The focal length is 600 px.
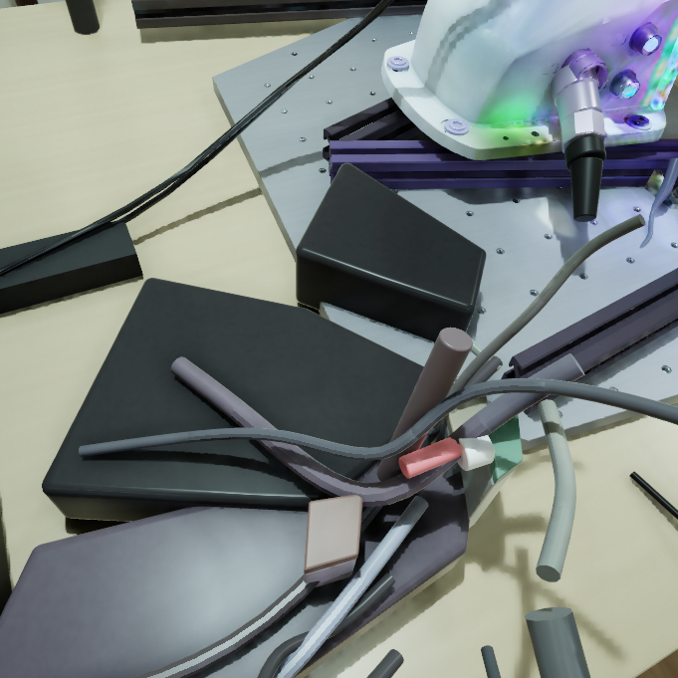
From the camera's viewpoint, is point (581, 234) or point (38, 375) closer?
point (38, 375)

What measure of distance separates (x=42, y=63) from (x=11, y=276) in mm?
280

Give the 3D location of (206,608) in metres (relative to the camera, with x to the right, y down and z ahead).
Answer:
(-0.055, 0.111, 0.244)

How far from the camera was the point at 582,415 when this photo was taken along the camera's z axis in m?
0.331

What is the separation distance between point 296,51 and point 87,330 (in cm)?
33.4

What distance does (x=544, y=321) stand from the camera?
1.216 feet

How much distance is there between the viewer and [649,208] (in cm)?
44.1

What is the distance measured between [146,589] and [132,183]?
305 millimetres

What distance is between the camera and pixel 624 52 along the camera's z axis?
0.394m

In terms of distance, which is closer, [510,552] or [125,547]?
[125,547]

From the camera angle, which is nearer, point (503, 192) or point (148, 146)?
point (503, 192)

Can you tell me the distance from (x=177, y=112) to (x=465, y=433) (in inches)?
15.52

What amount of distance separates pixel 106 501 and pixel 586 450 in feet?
0.828

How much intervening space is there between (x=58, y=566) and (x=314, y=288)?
199mm

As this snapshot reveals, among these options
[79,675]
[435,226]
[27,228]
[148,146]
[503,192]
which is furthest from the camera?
[148,146]

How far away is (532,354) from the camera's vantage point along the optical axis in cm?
32.3

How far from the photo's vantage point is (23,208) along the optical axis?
0.424 m

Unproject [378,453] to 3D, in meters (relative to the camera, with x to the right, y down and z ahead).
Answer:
(0.015, 0.044, 0.229)

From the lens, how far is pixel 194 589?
248 mm

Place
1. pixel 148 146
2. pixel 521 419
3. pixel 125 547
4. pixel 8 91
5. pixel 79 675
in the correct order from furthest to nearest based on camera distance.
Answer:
pixel 8 91
pixel 148 146
pixel 521 419
pixel 125 547
pixel 79 675

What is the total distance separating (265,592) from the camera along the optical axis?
0.249 m

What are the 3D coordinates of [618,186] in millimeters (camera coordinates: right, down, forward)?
(212, -115, 455)

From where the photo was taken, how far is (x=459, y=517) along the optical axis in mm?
273
